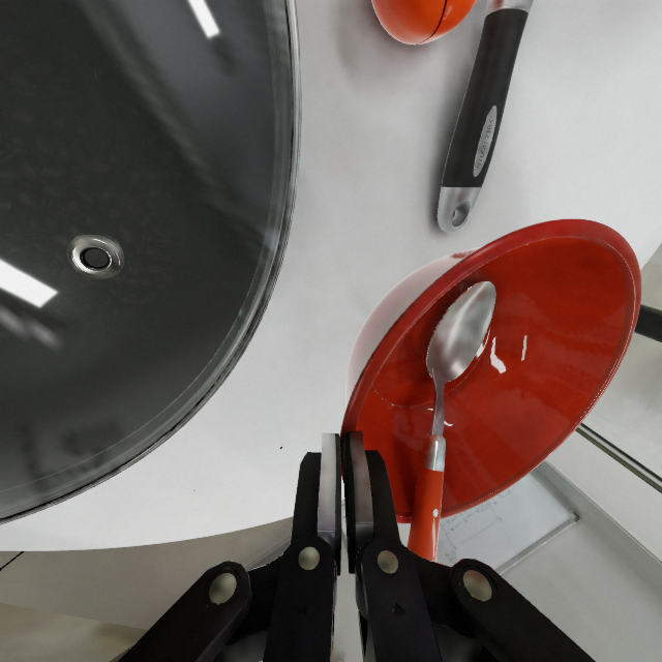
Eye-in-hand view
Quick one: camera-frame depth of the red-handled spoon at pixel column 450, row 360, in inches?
approx. 7.1 in
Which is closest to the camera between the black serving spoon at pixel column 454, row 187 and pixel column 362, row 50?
pixel column 362, row 50
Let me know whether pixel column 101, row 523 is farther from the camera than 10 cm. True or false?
true
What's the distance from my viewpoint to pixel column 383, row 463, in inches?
approx. 3.9 in
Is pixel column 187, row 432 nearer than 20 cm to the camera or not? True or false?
false
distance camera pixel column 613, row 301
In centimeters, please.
approx. 14.2 cm
